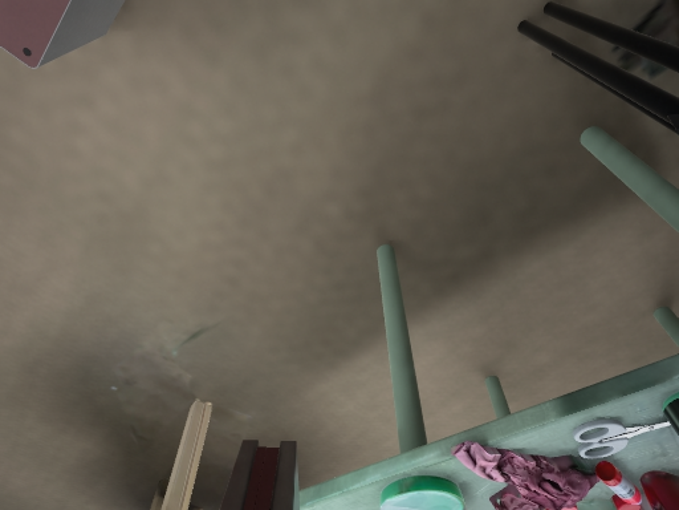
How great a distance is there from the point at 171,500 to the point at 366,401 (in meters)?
0.743

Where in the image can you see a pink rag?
[521,474]

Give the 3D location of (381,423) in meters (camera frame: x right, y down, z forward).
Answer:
(0.170, 0.685, 1.807)

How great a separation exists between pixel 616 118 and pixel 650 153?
14.8 cm

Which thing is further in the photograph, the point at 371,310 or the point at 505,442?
the point at 371,310

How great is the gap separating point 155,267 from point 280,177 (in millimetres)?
495

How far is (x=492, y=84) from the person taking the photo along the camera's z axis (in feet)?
3.297

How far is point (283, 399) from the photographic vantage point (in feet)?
5.612

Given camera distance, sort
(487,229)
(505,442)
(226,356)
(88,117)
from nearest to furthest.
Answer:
(505,442)
(88,117)
(487,229)
(226,356)

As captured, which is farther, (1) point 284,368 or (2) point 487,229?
(1) point 284,368

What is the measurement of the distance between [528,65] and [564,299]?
757mm

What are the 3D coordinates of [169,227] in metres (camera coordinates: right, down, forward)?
(-0.476, -0.076, 1.237)

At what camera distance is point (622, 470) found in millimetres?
582

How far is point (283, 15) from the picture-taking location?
92.1 cm

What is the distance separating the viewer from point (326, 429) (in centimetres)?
183.6

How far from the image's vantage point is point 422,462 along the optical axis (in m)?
0.580

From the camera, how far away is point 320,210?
3.950ft

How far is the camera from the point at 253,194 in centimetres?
117.4

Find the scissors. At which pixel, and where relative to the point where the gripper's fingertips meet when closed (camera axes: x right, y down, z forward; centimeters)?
(609, 433), offset (32.9, 15.6, 41.3)
